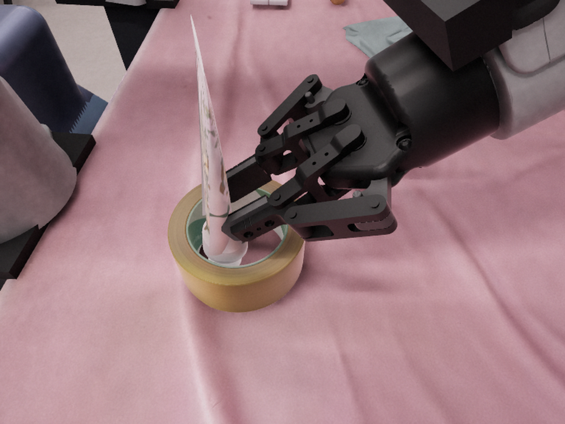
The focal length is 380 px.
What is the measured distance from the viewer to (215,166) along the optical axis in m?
0.20

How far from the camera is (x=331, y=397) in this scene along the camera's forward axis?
0.858 ft

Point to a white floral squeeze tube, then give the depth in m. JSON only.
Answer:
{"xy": [208, 133], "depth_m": 0.179}

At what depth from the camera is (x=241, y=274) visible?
0.27 m

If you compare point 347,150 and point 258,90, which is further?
point 258,90

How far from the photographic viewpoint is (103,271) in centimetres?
32.0

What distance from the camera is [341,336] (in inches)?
11.35

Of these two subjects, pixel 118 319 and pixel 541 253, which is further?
pixel 541 253

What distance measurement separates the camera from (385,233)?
208 mm

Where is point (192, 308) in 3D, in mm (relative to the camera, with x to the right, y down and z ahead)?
(-71, 76, 296)

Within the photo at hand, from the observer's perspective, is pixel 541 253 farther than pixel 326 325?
Yes

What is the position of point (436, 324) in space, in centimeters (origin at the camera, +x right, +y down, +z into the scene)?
(12.1, 8.9, 29.4)

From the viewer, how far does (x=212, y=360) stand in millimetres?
273

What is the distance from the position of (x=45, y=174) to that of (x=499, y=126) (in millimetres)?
358

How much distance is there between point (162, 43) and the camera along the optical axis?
552 mm

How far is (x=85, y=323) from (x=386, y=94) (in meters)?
0.27

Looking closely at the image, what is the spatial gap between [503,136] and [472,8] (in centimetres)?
10.1

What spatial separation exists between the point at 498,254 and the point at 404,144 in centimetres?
19.5
